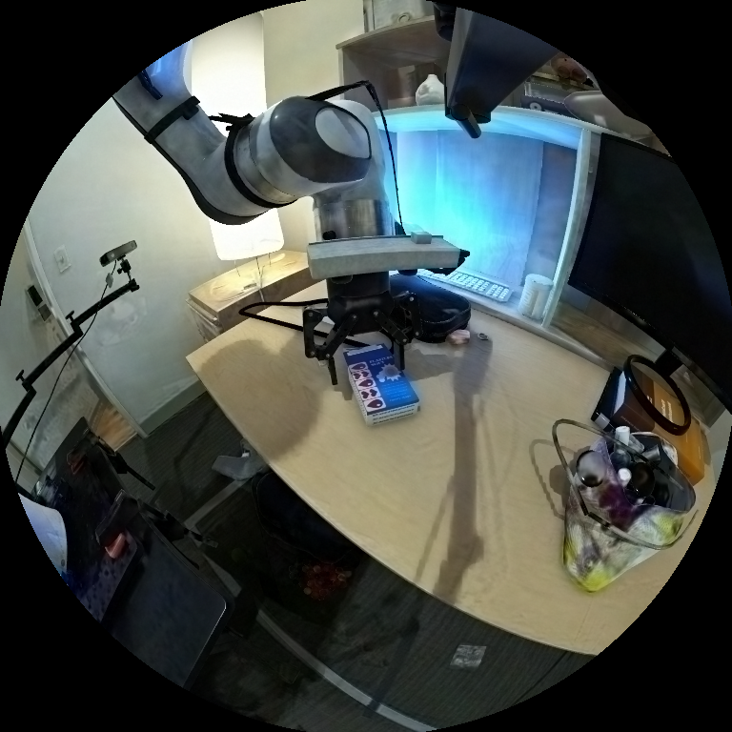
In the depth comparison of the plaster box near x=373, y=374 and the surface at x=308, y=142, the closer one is the surface at x=308, y=142.
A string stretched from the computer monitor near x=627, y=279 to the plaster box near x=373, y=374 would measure 49 centimetres.
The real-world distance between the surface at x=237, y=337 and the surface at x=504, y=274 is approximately 76 centimetres.
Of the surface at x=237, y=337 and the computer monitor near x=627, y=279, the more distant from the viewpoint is the surface at x=237, y=337.
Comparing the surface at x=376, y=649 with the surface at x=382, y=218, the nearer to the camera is the surface at x=382, y=218.
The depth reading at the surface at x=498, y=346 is 47 centimetres.
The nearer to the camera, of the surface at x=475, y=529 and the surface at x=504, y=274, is the surface at x=475, y=529.
